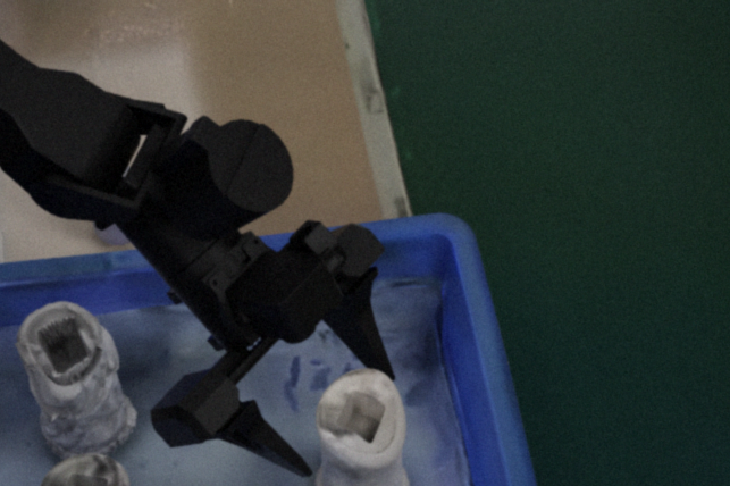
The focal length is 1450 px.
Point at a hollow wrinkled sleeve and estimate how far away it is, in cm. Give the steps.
Position in the image: (73, 386)
Endpoints: (33, 392), (118, 367)
Size in the image = sqrt((118 - 33)^2 + (392 - 367)^2) = 89 px
True size: about 5.9 cm
Depth = focal length * true size / size in the image = 1450 * 5.9 / 89 = 96.1 cm
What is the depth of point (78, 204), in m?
0.867
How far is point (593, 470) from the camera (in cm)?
107.1
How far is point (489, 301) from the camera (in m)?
1.010
